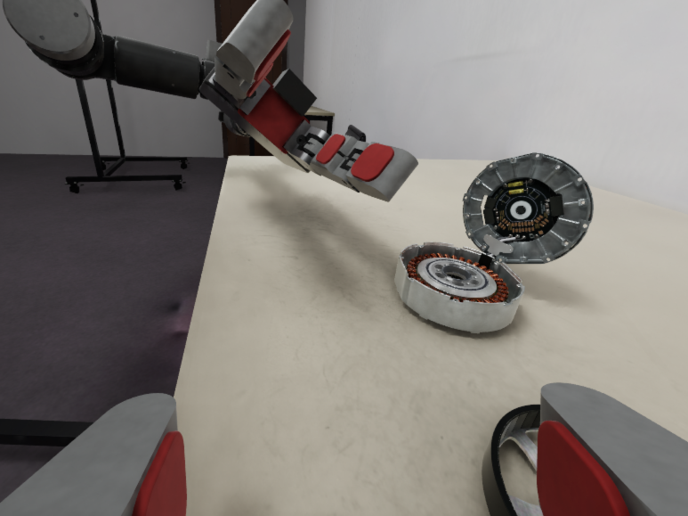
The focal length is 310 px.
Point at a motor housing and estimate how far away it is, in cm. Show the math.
Position in the image: (493, 293)
Edge pixels: (424, 318), (574, 168)
Size in the image = sqrt((574 - 424)^2 + (318 - 168)^2) = 212 px
Actual size ≈ 16.3 cm
Distance = focal length * actual size / size in the image = 310 * 16.3 / 212 = 23.8 cm
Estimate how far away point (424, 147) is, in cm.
136.2
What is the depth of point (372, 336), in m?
0.223
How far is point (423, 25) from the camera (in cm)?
134.3
